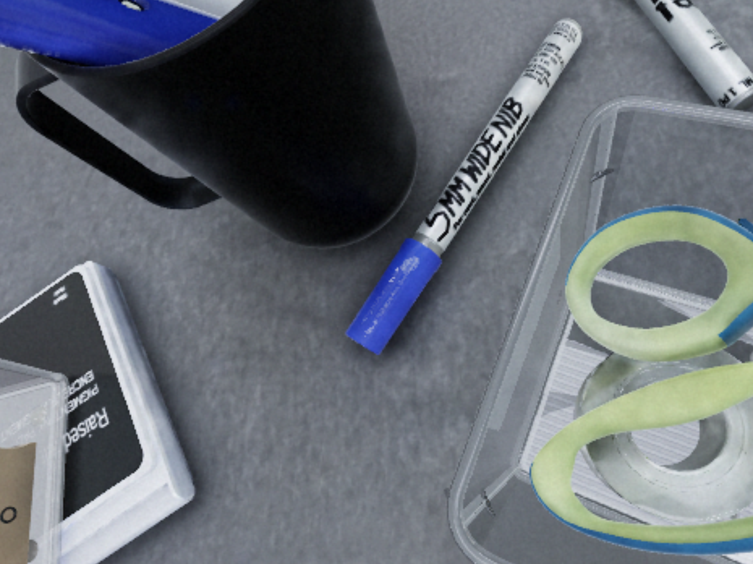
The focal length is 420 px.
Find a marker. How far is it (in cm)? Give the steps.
Location: (462, 188)
Opposite edges: (426, 247), (576, 21)
Size in pixels = sqrt((576 - 426)**2 + (247 - 21)**2) = 271 px
True size ~ 11.6 cm
Depth = focal length * true size / size in pixels = 420 * 11.6 / 271 = 18.0 cm
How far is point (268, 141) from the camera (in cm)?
11.0
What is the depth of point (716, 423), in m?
0.125
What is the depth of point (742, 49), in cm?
17.0
